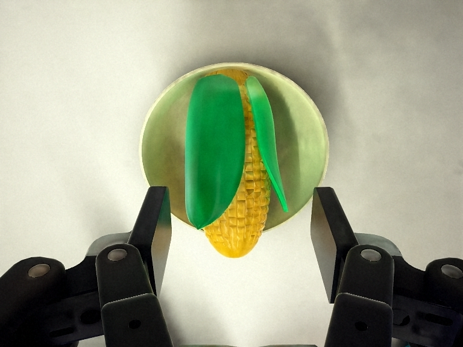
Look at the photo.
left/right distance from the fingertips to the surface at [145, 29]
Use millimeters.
Roughly 43 millimeters left for the surface at [145, 29].
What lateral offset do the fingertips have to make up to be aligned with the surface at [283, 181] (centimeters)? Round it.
2 centimeters right to line up with the surface at [283, 181].
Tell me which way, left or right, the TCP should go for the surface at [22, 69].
It's left for the surface at [22, 69].
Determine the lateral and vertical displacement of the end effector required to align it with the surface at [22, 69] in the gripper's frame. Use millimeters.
In the end effector's frame, pointing the fingers straight at the surface at [22, 69] calls for a shift of 104 millimeters left and 35 millimeters up.
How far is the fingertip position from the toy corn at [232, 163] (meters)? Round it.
It's 0.02 meters.
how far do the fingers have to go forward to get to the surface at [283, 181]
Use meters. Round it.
0.05 meters.
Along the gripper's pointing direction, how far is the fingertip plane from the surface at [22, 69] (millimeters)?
Around 68 millimeters to go.
